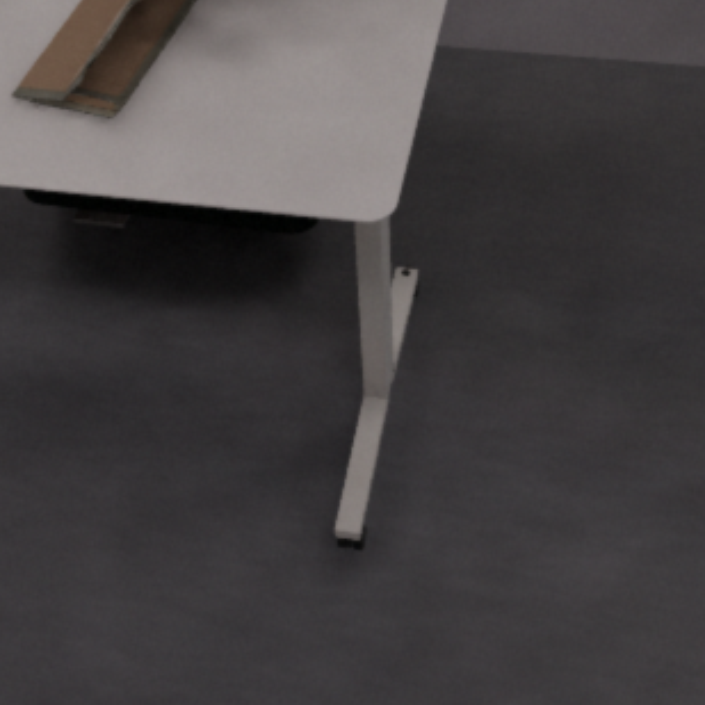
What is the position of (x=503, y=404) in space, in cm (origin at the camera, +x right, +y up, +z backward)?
(26.4, -9.2, -276.1)

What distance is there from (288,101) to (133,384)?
87.7 cm

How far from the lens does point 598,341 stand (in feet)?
9.34

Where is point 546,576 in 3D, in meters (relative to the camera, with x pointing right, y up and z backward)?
(0.311, -0.361, -2.537)

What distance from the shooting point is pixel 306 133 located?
2.06 m

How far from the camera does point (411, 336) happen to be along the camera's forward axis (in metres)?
2.87

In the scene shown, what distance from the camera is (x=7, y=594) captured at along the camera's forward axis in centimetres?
253.9

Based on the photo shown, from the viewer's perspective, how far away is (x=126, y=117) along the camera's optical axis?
82.73 inches

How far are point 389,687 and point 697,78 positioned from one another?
5.109 ft

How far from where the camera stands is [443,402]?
2768 mm

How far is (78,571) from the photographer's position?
2.56 meters

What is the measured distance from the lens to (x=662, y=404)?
2.75 metres

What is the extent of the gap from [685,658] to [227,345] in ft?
3.23

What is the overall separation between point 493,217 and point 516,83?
407 millimetres

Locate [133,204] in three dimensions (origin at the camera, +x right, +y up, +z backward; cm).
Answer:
(-41.8, 28.3, -288.9)

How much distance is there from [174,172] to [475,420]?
92.0cm

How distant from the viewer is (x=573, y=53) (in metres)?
3.36
